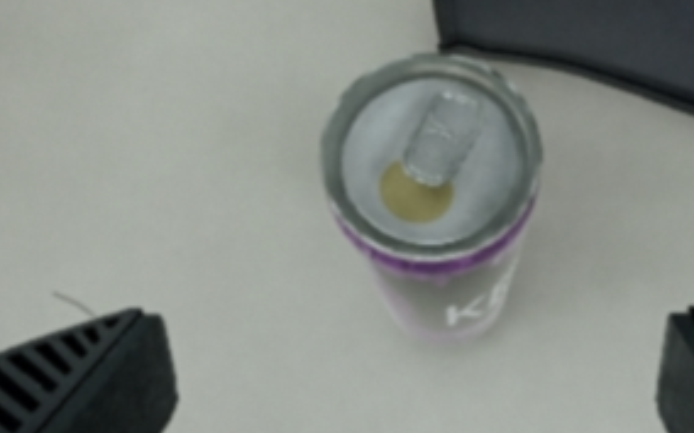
what is distance of the beverage can @ x=397, y=157 to the camera
[cm] 16.3
The surface at x=621, y=62 is how far from the camera? [cm] 29.2
From this vantage point, how far off is the surface at x=599, y=8? [cm] 25.7
Depth to the surface at x=6, y=162, please. [cm] 36.0
